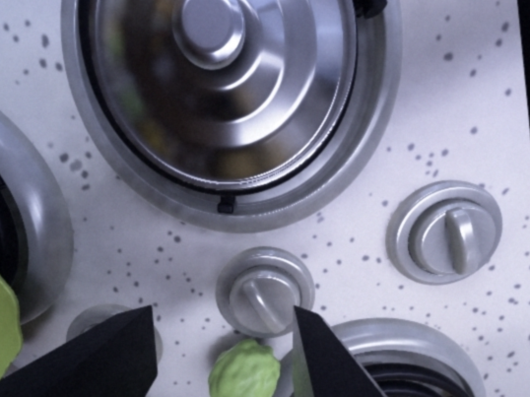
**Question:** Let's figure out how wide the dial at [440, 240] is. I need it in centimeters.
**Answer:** It's about 3.6 cm across.

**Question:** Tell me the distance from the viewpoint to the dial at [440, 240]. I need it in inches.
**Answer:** Roughly 3.9 in from the viewpoint.

